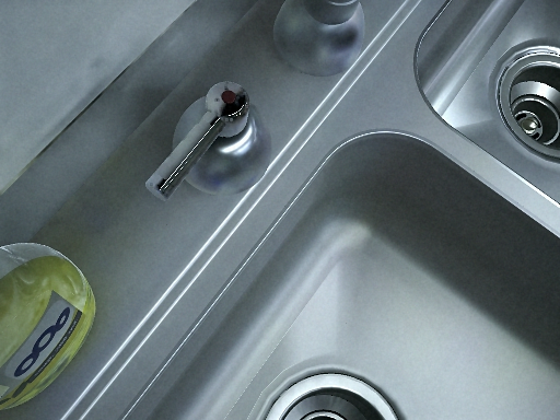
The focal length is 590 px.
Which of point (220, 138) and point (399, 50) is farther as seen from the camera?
point (399, 50)

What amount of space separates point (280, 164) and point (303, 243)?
118 millimetres

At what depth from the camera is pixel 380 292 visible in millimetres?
471

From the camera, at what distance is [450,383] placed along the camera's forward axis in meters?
0.459

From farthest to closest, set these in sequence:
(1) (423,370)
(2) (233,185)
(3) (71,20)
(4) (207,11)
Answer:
1. (1) (423,370)
2. (4) (207,11)
3. (2) (233,185)
4. (3) (71,20)

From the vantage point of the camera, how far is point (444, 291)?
0.473 m

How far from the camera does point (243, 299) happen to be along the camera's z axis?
1.391ft

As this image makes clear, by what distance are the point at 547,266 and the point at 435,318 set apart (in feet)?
0.334

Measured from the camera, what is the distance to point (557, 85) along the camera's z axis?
594 millimetres

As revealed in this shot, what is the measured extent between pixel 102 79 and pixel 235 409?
0.249 metres

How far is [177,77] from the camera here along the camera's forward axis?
14.37 inches

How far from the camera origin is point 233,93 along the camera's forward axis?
289 millimetres

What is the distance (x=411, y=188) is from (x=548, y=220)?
0.096 metres

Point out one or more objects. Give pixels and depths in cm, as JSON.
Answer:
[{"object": "faucet handle", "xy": [229, 118], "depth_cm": 28.8}]

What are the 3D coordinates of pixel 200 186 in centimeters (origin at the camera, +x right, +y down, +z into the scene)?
(-4.5, -1.3, 33.4)

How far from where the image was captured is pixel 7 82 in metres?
0.268

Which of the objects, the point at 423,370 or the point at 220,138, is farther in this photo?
the point at 423,370

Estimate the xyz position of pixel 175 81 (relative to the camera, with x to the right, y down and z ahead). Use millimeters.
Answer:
(-65, -80, 364)
